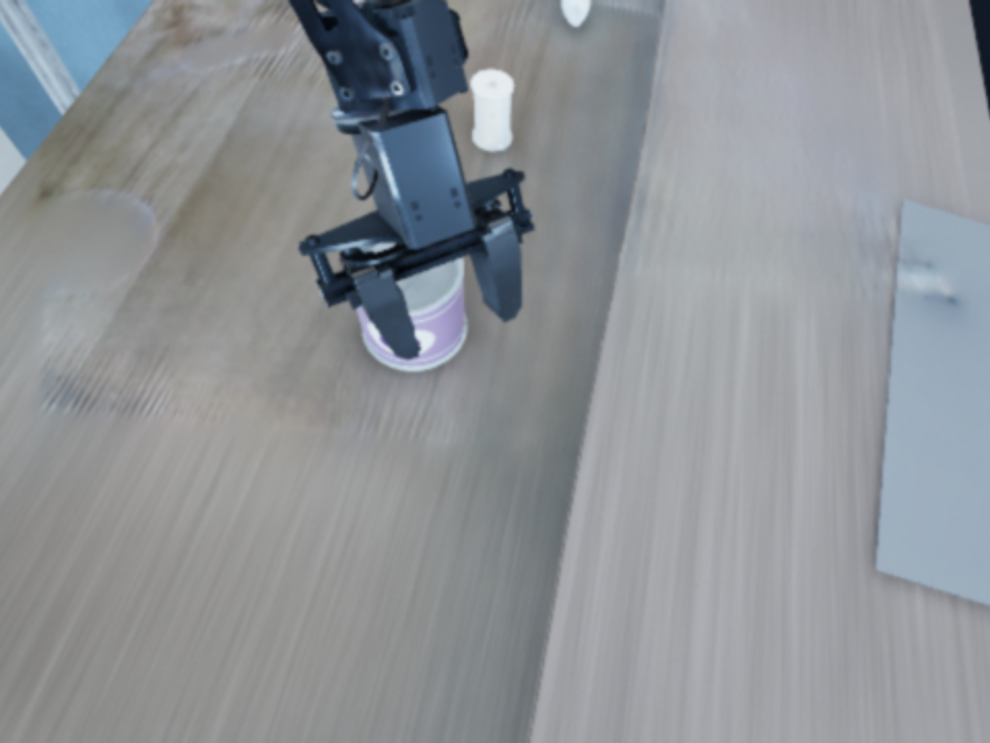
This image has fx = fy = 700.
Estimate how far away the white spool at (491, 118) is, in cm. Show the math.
Physical size ~ 5.5 cm
Edge pixels: (491, 70), (491, 150)
Size in pixels = 150 - 70 = 80 px
Depth = focal length * physical size / size in pixels = 700 * 5.5 / 80 = 48.1 cm
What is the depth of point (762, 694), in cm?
24.0
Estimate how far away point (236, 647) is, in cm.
33.9
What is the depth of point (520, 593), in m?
0.369
